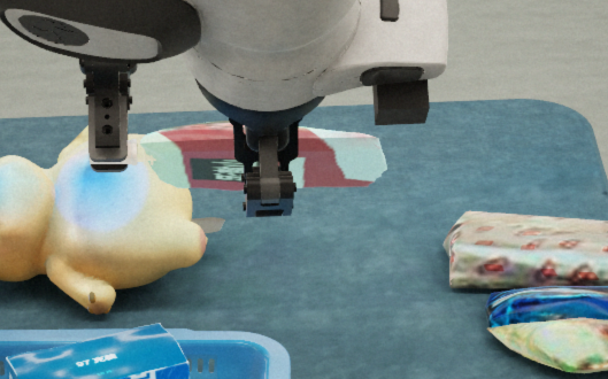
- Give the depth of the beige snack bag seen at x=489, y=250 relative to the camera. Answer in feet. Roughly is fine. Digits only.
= 6
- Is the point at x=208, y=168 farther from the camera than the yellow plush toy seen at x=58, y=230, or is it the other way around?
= yellow plush toy seen at x=58, y=230
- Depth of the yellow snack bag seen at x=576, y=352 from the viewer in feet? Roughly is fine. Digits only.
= 5
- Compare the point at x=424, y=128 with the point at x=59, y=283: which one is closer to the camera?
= point at x=59, y=283
